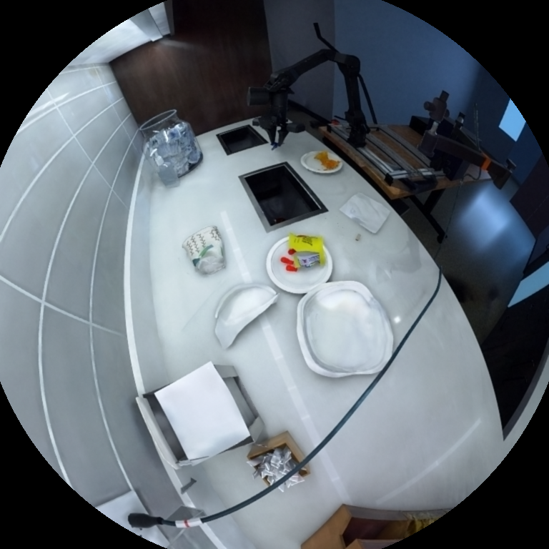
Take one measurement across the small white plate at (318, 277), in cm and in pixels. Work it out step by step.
Real size ≈ 14.9 cm
Edge pixels: (266, 259), (330, 273)
Apparent size = √((330 − 266)² + (273 − 259)²) = 66 px
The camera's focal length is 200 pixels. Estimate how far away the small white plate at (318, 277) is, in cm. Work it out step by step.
Distance = focal length × real size / apparent size = 200 × 14.9 / 66 = 45.2 cm
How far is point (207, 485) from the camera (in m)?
0.244
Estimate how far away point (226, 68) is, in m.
0.603
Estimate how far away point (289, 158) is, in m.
0.674
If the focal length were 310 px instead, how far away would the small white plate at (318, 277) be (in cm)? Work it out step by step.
Distance = focal length × real size / apparent size = 310 × 14.9 / 66 = 70.0 cm
